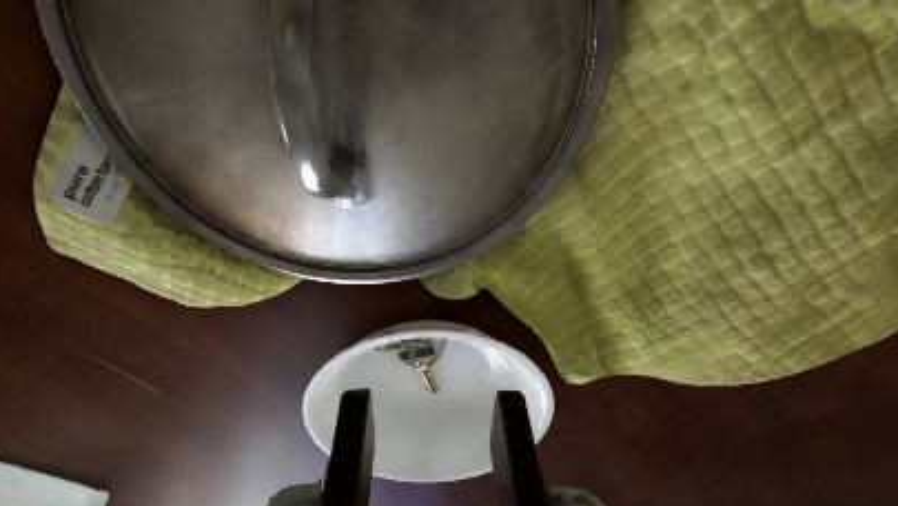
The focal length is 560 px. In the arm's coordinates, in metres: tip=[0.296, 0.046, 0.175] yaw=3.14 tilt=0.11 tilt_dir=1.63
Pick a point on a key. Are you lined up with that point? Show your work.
Key: at (415, 353)
Where the gripper would land: (424, 189)
Offset right in the picture ≈ -0.004 m
Offset up in the picture ≈ -0.115 m
Picture right, in the arm's axes = (cos(yaw), sin(yaw)) = (cos(3.14), sin(3.14)) = (-1.000, 0.002)
Picture up, in the arm's axes = (-sin(yaw), cos(yaw)) = (-0.002, -1.000)
Move = offset right × picture right + offset up × picture up = -0.004 × (-1.000, 0.002) + (-0.115) × (-0.002, -1.000) = (0.004, 0.115) m
Target = tip + move = (0.296, 0.046) + (0.004, 0.115) = (0.300, 0.161) m
Distance to move = √(0.004² + 0.115²) = 0.115 m
Lined up (within 0.02 m)? 0.115 ≥ 0.02, so no
